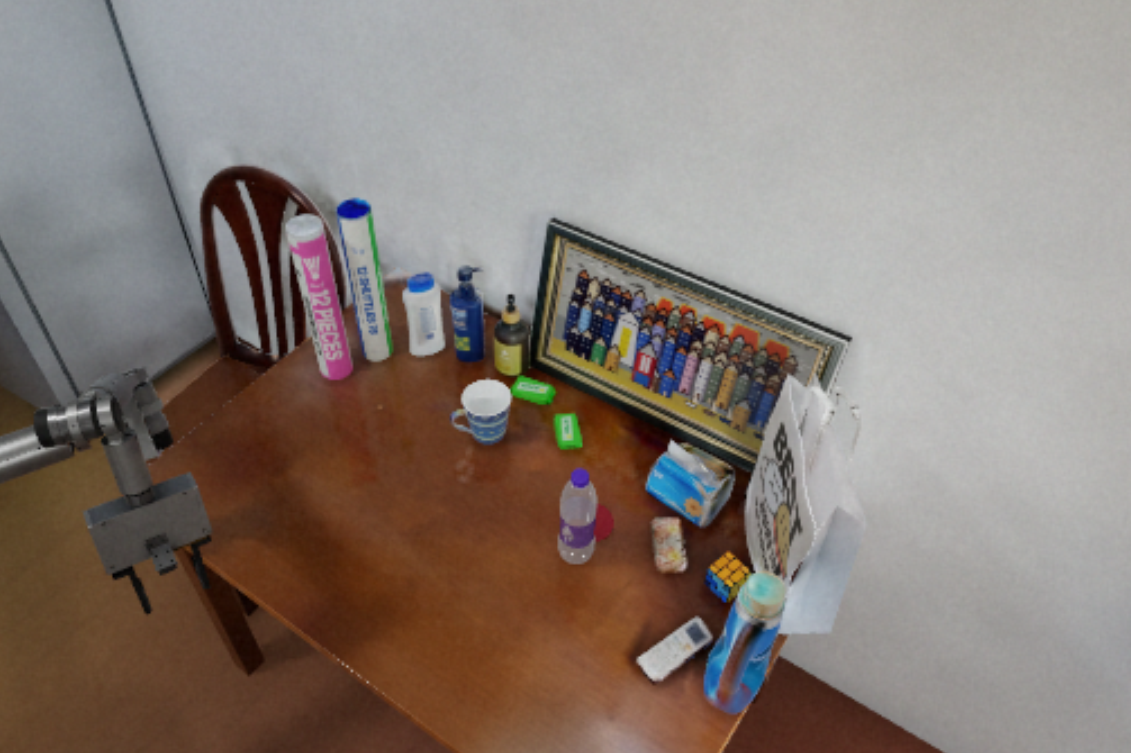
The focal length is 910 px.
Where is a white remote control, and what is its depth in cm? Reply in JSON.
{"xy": [682, 646], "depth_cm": 149.8}
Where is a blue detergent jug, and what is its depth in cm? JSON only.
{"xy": [731, 664], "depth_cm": 133.7}
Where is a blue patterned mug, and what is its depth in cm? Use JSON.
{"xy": [493, 410], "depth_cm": 183.4}
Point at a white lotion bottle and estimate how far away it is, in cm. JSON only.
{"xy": [421, 304], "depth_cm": 188.0}
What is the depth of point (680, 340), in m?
1.74
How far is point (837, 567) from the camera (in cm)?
139.7
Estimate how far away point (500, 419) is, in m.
1.75
